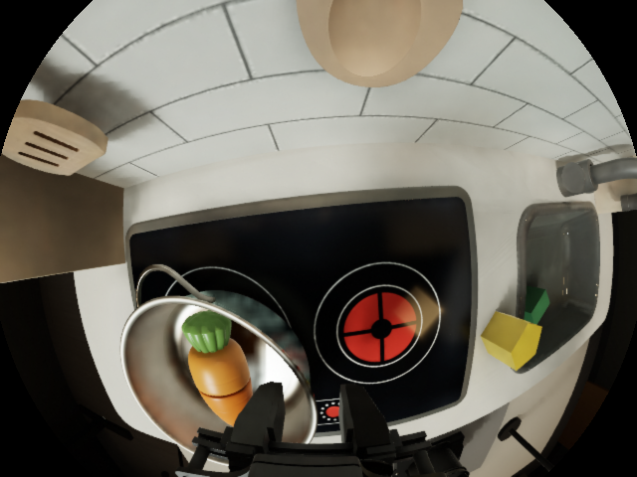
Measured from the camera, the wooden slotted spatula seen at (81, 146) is 4.5cm away.
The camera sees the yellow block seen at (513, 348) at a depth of 10.4cm.
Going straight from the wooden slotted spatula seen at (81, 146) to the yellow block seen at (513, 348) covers 25.7cm.
